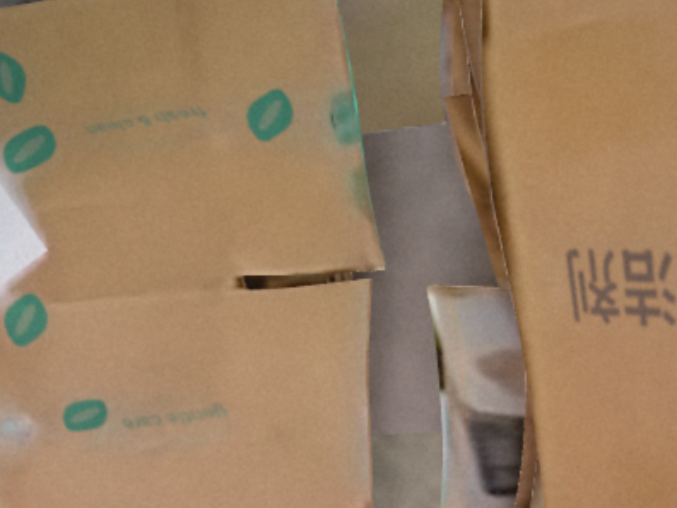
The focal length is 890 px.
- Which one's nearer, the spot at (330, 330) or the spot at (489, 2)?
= spot at (489, 2)
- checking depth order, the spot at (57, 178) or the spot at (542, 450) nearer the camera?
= spot at (542, 450)
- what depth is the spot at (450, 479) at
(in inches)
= 20.0
